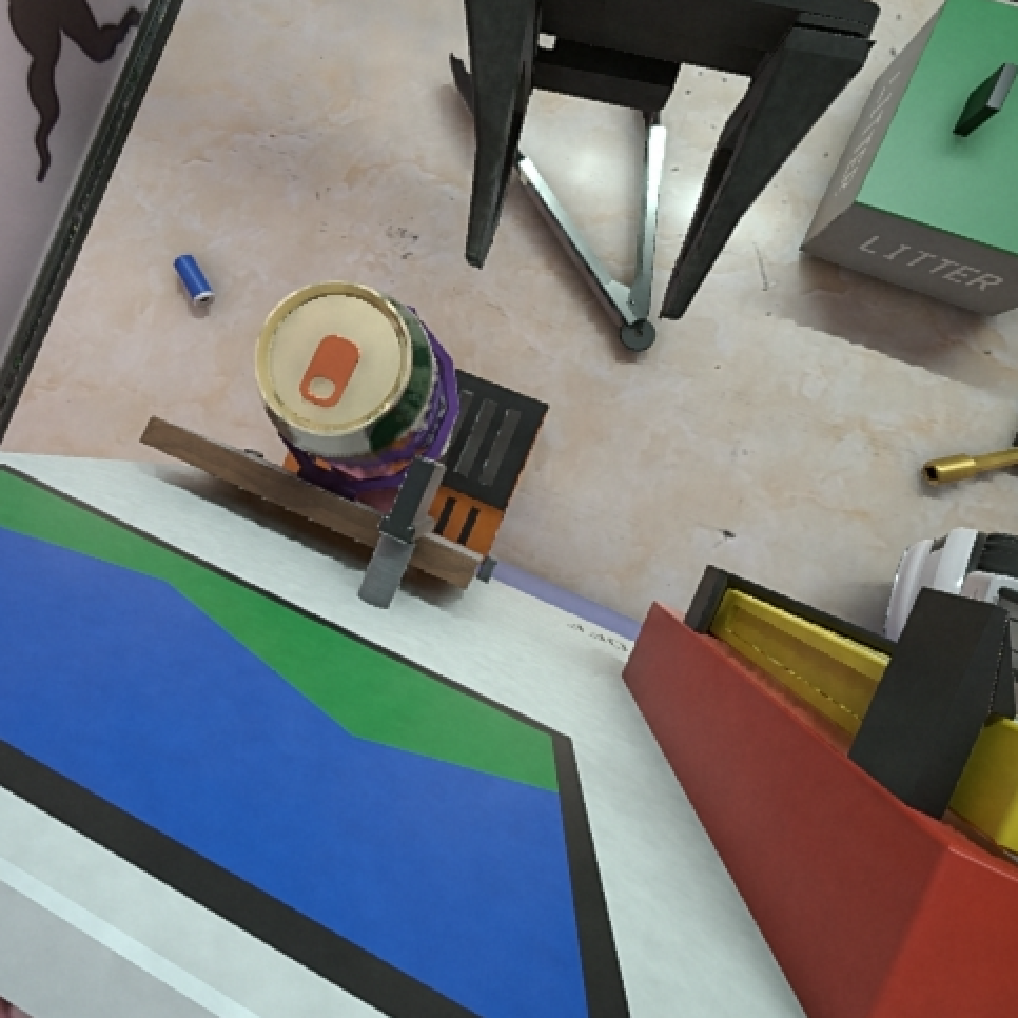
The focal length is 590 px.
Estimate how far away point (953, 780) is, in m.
0.085
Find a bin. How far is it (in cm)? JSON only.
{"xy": [936, 211], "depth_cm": 33.5}
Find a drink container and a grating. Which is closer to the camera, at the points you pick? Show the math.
Drink container: pixel (390, 407), depth ≈ 19.5 cm
Grating: pixel (532, 414), depth ≈ 36.5 cm
Depths: 19.5 < 36.5
Closer to the camera: drink container
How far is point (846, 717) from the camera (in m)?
0.115
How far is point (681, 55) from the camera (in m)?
0.195
